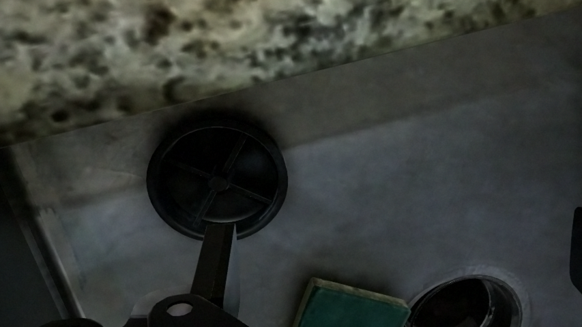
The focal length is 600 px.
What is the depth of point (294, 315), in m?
0.429
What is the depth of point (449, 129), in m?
0.400
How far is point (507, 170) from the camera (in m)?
0.420
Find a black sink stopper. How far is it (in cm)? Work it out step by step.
Location: (184, 174)
Edge pixels: (146, 179), (287, 176)
Apparent size = sqrt((287 - 146)^2 + (179 - 176)^2) = 141 px
True size ≈ 8.2 cm
Depth = focal length * true size / apparent size = 600 * 8.2 / 141 = 34.9 cm
